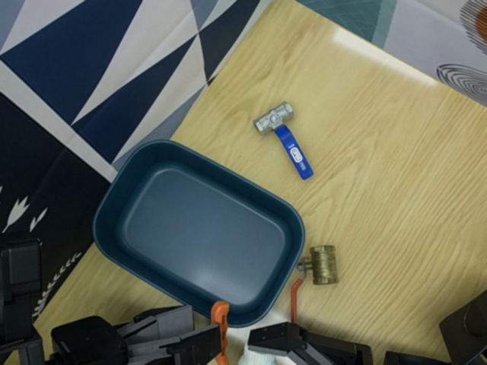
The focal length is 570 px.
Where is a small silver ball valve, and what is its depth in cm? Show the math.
Pixel: (292, 147)
Endpoints: (268, 110), (310, 176)
Apparent size = √((310 - 268)² + (176 - 110)²) = 78 px
Physical size ≈ 10.3 cm
Depth = focal length × physical size / apparent size = 570 × 10.3 / 78 = 75.3 cm
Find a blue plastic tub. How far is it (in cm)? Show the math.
Pixel: (240, 239)
Endpoints: (112, 182), (286, 282)
Apparent size = √((286 - 112)² + (282 - 182)²) = 201 px
Physical size ≈ 24.7 cm
Depth = focal length × physical size / apparent size = 570 × 24.7 / 201 = 70.0 cm
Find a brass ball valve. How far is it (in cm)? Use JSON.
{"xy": [326, 255], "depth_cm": 70.3}
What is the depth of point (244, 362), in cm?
55.9
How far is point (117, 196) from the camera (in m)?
0.72
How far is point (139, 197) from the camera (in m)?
0.76
